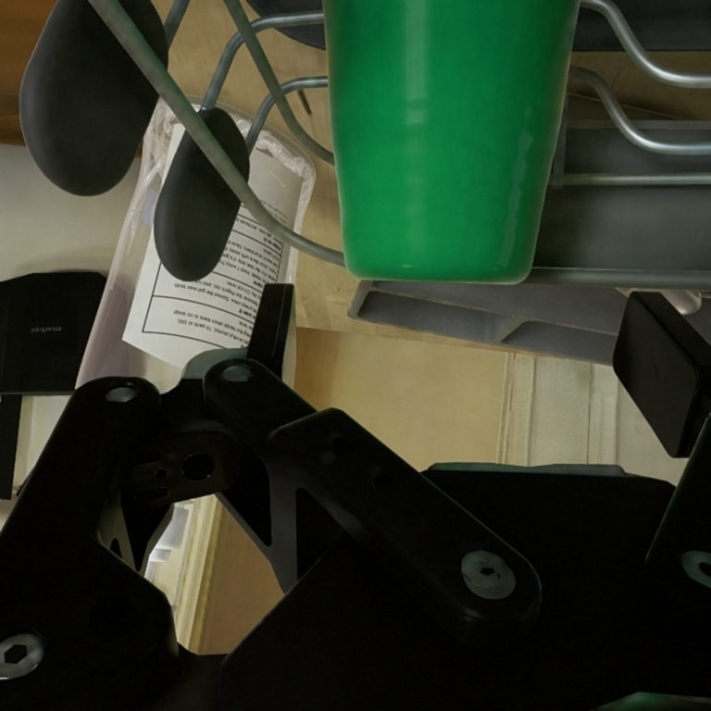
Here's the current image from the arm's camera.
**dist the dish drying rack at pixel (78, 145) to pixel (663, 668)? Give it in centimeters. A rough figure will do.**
16 centimeters

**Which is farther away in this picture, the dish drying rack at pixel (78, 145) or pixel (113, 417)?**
the dish drying rack at pixel (78, 145)

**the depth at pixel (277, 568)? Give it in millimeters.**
111 millimeters

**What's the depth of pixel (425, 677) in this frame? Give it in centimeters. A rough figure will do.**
7 centimeters

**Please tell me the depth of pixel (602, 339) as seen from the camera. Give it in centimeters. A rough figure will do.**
55 centimeters

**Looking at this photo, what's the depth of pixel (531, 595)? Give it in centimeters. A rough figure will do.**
7 centimeters

